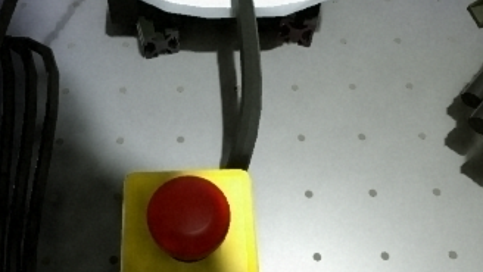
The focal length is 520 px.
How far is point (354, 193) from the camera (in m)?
0.330
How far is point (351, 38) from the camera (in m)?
0.388
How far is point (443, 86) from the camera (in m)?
0.368
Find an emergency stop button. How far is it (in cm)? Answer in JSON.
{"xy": [205, 247], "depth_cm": 22.4}
